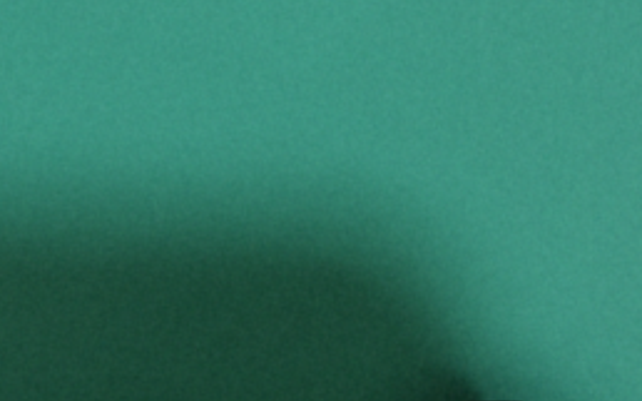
The distance from the camera to point (260,337) is 3 inches.
In this image, the depth of point (162,51) is roughly 3 inches.
From where the picture was taken, point (172,93) is about 3 inches away.
Point (571,43) has a depth from the camera of 3 inches.
Along the camera's viewing axis, point (533,379) is 3 inches out.
The z-distance from the camera to point (240,90) is 3 inches.
The distance from the camera to point (18,317) is 4 inches.
